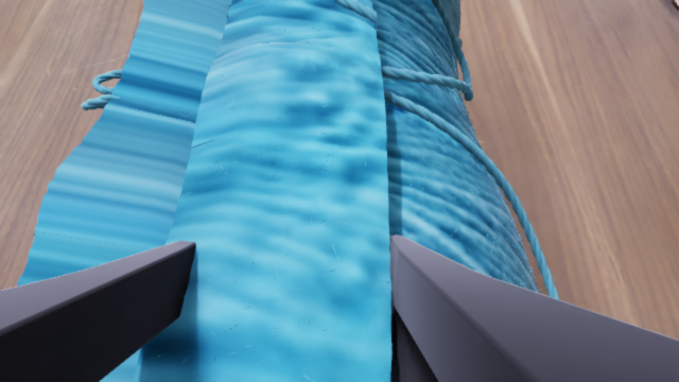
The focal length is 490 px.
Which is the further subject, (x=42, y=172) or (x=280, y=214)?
(x=42, y=172)

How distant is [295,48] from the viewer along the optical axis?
0.346 feet

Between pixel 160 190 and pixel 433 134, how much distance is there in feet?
0.244

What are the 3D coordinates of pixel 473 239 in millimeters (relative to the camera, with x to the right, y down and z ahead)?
(29, 10, 107)

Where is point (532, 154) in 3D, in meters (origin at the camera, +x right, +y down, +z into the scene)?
(0.143, -0.027, 0.366)

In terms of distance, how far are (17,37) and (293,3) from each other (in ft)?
1.417

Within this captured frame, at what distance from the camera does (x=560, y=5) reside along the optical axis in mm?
477

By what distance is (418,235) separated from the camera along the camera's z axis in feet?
0.325

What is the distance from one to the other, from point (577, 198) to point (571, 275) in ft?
0.203

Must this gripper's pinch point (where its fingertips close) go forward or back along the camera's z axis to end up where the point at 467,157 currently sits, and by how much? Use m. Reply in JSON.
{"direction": "forward", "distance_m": 0.032}

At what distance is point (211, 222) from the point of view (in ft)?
0.265

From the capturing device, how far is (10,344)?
0.037 m

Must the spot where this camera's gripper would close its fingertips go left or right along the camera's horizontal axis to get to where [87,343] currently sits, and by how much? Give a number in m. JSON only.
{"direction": "left", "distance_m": 0.017}

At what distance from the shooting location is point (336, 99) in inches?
3.81

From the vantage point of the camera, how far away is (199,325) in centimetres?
6.9

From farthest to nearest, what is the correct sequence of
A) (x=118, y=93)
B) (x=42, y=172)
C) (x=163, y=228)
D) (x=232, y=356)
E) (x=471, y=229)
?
(x=42, y=172) → (x=118, y=93) → (x=163, y=228) → (x=471, y=229) → (x=232, y=356)

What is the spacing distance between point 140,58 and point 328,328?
0.128m

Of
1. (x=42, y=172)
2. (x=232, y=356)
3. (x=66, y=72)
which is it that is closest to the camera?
(x=232, y=356)

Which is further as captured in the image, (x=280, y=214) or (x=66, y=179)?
(x=66, y=179)

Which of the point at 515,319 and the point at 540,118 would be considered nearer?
the point at 515,319

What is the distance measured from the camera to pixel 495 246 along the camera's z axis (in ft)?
0.365

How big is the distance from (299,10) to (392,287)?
0.075m

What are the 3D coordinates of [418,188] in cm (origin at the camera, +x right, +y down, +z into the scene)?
(1.7, -0.1, 10.7)

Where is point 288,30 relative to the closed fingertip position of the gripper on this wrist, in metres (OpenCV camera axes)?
(-0.005, -0.052, 0.022)

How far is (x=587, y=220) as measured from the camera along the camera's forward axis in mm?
332

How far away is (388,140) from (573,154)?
303 mm

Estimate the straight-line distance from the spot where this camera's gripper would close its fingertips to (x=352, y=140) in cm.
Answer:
2.6
